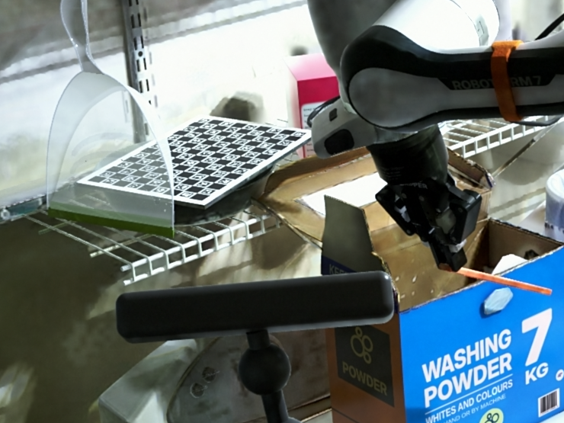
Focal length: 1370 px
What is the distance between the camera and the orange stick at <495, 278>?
The camera is 5.0 feet from the orange stick at <495, 278>.
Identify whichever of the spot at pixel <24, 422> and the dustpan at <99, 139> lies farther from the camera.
The spot at pixel <24, 422>, I'd say.
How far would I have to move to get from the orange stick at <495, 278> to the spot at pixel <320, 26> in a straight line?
Approximately 1.2 feet.
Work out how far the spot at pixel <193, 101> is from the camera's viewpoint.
Approximately 6.9 feet.
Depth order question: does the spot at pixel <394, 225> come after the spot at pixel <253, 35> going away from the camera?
no
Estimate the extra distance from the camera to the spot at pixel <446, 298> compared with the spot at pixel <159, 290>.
The spot at pixel <446, 298> is farther by 2.6 feet.
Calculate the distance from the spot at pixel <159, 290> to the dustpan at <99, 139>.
Looks like 2.6 feet.
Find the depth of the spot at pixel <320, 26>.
Depth: 4.3 feet.
